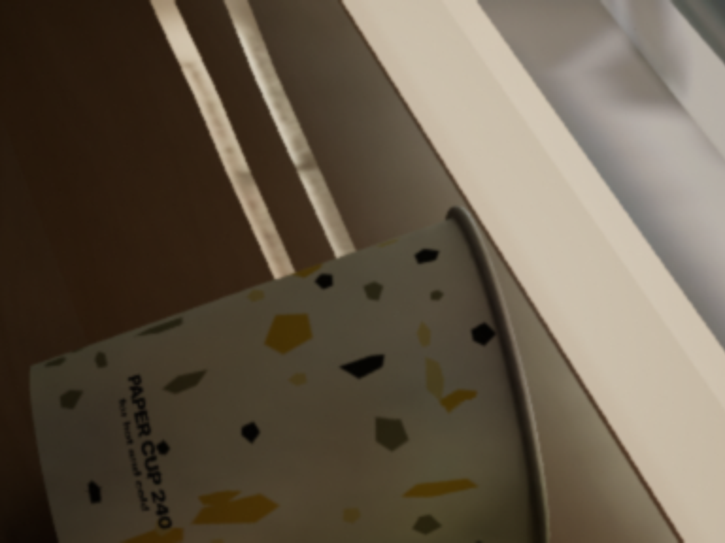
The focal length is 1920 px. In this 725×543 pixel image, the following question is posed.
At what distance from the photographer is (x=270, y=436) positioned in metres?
0.423

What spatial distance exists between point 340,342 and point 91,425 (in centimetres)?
5.9

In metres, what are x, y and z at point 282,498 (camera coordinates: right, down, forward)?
(-0.018, 0.050, 0.425)

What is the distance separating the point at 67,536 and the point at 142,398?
3.5 centimetres

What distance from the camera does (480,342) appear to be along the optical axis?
42.3 centimetres

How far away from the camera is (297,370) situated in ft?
1.399

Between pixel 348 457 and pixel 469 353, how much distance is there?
1.38 inches

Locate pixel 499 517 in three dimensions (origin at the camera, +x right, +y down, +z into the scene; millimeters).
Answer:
(31, 55, 431)

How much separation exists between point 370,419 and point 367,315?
2.4 cm

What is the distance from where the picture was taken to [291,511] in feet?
1.399

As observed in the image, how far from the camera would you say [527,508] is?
43.0cm

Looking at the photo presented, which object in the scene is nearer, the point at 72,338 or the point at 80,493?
the point at 80,493

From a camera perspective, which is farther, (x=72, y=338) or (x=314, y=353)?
(x=72, y=338)

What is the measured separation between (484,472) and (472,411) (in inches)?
0.56

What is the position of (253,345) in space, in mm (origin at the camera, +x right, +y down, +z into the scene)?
(-24, 17, 432)

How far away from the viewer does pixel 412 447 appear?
1.387ft

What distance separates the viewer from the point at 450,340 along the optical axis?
424 millimetres

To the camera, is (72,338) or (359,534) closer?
(359,534)

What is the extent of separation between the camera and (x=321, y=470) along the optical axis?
0.424 m

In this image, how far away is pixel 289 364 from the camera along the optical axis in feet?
1.402

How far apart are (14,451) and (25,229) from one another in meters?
0.088
